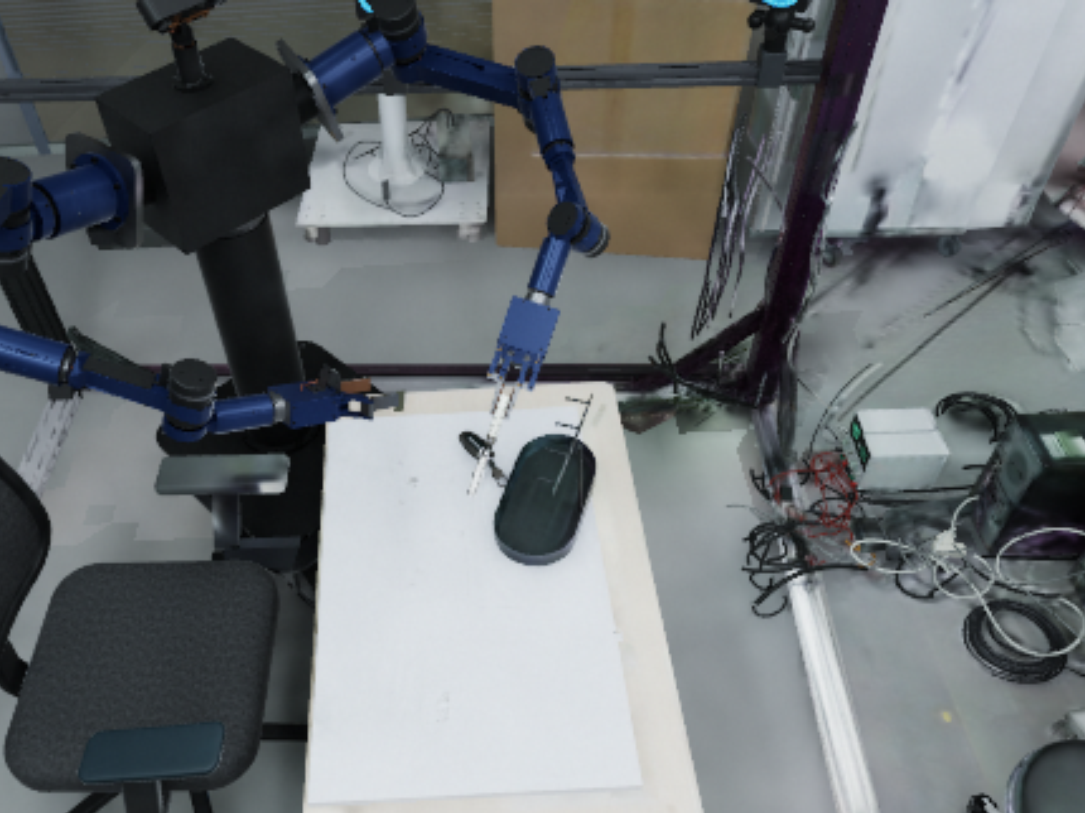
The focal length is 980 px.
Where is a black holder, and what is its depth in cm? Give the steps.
Location: (528, 536)
Opposite edges: (512, 464), (592, 491)
Size in pixels = sqrt((592 - 512)^2 + (491 - 464)^2) = 84 px
Physical size: about 16.3 cm
Depth = focal length * physical size / size in pixels = 980 * 16.3 / 84 = 190.2 cm
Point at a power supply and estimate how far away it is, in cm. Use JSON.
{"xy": [907, 465], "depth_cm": 252.3}
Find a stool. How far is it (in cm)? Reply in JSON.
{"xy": [1066, 796], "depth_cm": 160.6}
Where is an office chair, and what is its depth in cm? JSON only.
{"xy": [140, 670], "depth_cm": 187.1}
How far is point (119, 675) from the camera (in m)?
1.87
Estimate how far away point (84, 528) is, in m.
2.67
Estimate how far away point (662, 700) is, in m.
1.58
